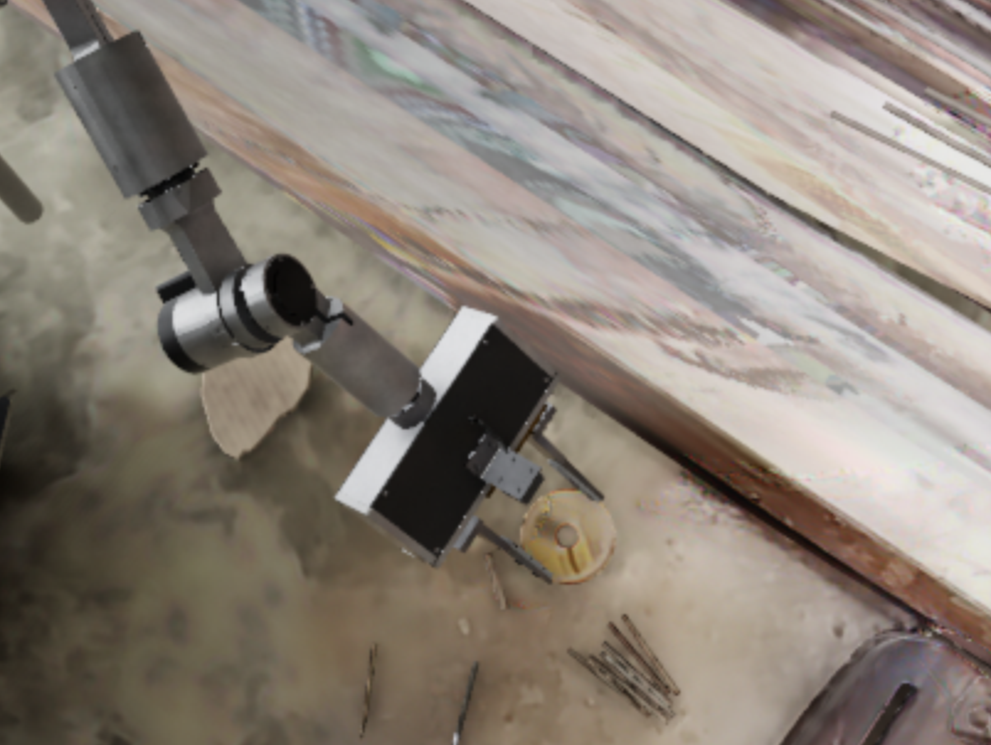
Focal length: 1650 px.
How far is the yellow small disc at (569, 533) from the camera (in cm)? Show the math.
True size ≈ 7.1 cm
Endpoints: (537, 498), (602, 569)
Apparent size = √((602 − 537)² + (569 − 498)²) = 96 px
Depth = focal length × true size ÷ apparent size = 1650 × 7.1 ÷ 96 = 122.0 cm
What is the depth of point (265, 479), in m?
1.25
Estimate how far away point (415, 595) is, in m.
1.22
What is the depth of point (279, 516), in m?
1.25
